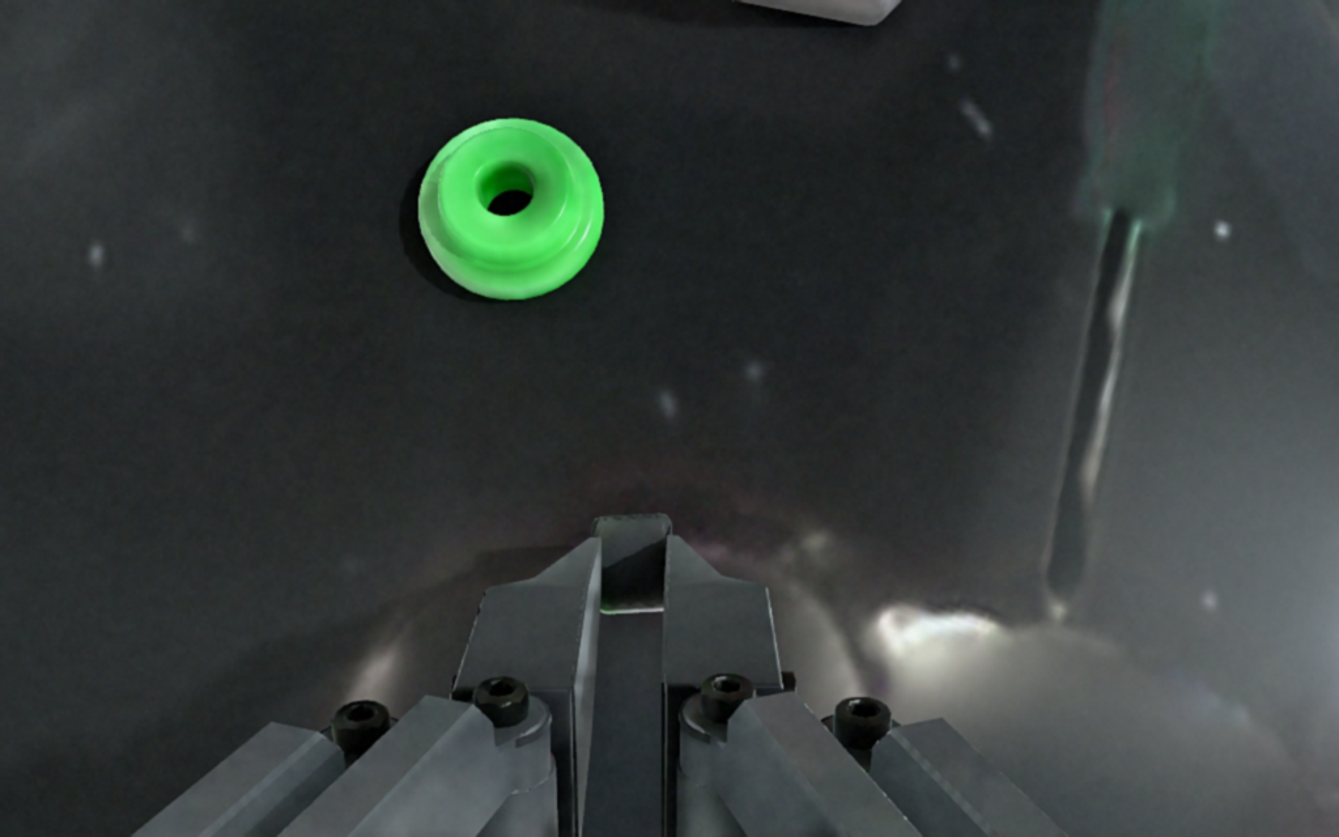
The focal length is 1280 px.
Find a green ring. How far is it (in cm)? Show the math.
Position in the image: (462, 215)
Edge pixels: (418, 209), (602, 209)
Apparent span = 602 − 418 = 184 px
Actual span ≈ 3.3 cm
Distance = focal length × actual span ÷ apparent span = 1280 × 3.3 ÷ 184 = 23.0 cm
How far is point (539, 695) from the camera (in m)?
0.131
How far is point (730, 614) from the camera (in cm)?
14.9
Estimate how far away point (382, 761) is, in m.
0.104
